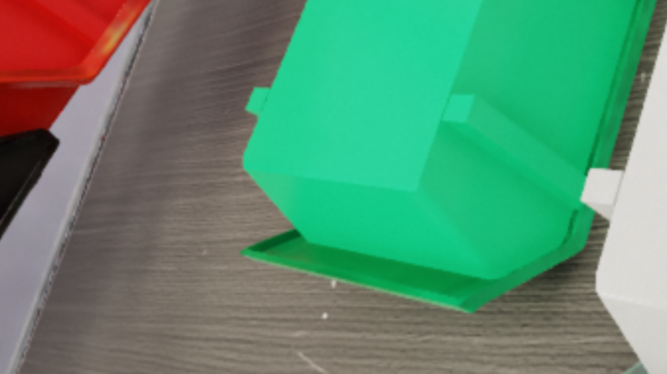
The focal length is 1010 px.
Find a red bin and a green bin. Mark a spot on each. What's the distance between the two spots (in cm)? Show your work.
Red bin: at (6, 12), depth ~ 41.4 cm
Green bin: at (501, 127), depth ~ 32.9 cm
Gap in the image plane ~ 19.9 cm
Depth gap = 41.4 - 32.9 = 8.5 cm
Total distance = sqrt(gap in the image plane**2 + depth gap**2) = sqrt(19.9**2 + 8.5**2) = 21.6 cm
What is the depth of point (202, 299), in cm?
49.6
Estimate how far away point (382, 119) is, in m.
0.344
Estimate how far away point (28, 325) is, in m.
0.631
